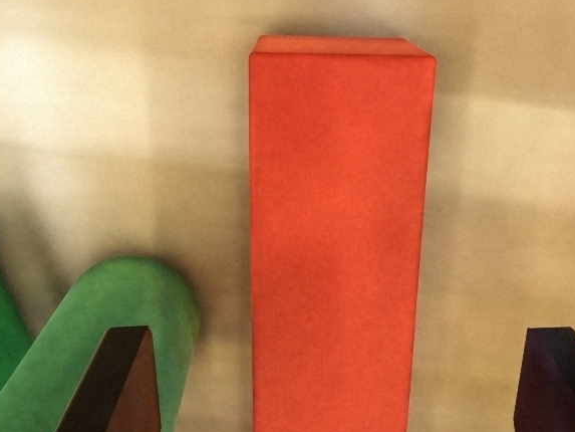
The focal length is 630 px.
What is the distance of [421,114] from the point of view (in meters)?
0.122

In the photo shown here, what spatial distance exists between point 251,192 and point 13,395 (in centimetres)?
5.9

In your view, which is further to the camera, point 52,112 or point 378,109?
point 52,112

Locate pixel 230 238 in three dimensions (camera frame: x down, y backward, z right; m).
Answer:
(0.006, -0.173, -0.016)

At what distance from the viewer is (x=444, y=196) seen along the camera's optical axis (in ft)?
0.550

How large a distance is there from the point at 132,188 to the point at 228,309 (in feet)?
0.143

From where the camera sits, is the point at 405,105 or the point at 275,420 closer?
the point at 405,105

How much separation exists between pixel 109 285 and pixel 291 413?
5.4 cm

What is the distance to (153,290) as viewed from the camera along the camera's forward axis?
16.1 cm

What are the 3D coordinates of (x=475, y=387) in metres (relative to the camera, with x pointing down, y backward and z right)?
(0.051, -0.189, 0.056)

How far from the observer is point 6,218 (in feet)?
0.561

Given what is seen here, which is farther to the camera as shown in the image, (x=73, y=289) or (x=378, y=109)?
(x=73, y=289)

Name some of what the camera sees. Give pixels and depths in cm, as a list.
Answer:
- red rectangular block [365,137]: 12.4 cm

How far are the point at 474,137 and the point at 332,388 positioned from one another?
0.072 metres

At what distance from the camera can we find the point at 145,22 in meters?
0.152

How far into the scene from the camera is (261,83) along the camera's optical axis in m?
0.120

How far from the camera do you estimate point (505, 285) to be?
17.7cm

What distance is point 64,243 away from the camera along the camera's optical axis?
0.569 ft
